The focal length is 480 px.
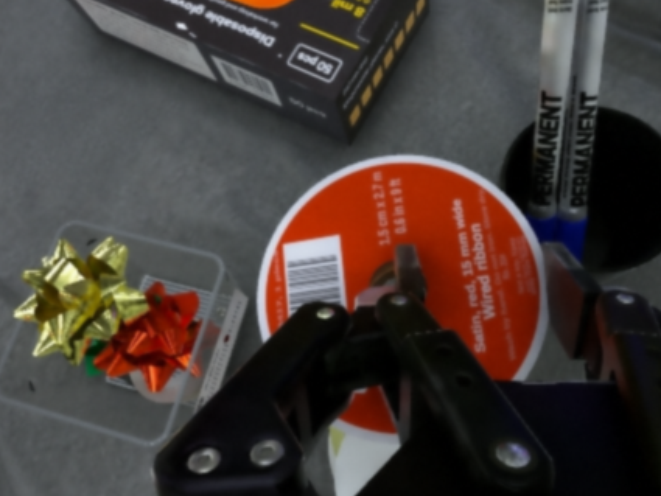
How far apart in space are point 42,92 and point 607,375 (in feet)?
1.495

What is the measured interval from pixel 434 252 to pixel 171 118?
0.294 metres

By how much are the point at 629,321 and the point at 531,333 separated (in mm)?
46

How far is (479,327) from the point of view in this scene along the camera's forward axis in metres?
0.154

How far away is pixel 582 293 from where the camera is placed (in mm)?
124

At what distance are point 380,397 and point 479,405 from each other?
3.15 inches

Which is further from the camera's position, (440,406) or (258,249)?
(258,249)

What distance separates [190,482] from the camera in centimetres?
7.4

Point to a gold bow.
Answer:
(70, 294)

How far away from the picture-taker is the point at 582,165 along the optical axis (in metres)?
0.225

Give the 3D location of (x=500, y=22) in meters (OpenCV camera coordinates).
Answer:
(0.133, -0.173, 0.369)

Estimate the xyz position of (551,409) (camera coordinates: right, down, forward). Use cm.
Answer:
(4.1, 3.0, 8.5)

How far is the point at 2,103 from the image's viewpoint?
0.419 meters

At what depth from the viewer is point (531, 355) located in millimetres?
148

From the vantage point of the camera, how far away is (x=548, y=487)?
0.208 feet

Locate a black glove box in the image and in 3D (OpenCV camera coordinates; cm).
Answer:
(335, 10), at (0.5, -15.5, 32.3)

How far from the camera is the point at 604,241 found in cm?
27.5

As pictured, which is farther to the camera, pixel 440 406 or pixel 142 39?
pixel 142 39
